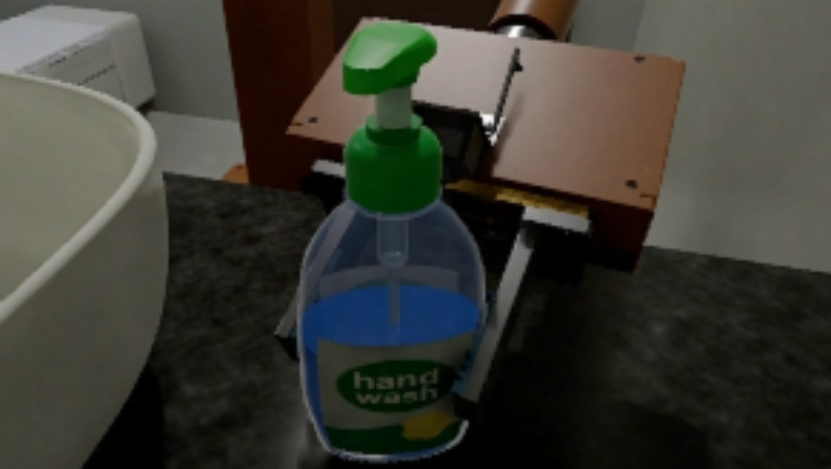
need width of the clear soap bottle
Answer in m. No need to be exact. 0.06 m
